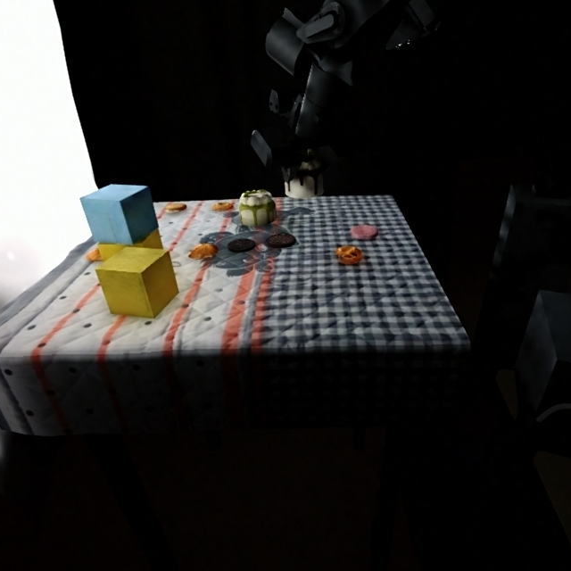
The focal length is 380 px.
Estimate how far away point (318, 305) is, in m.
0.459
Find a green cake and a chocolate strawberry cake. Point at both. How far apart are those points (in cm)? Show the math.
Green cake: at (259, 204), depth ≈ 67.1 cm
Chocolate strawberry cake: at (311, 184), depth ≈ 62.7 cm
Gap in the image plane ≈ 9.6 cm
Depth gap = 67.1 - 62.7 = 4.4 cm
Straight-line distance = sqrt(gap in the image plane^2 + depth gap^2) = sqrt(9.6^2 + 4.4^2) = 10.6 cm
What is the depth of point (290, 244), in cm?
60.4
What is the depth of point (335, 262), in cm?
55.2
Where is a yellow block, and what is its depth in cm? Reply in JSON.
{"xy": [145, 274], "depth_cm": 42.6}
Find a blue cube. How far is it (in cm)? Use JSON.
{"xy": [130, 204], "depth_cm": 48.2}
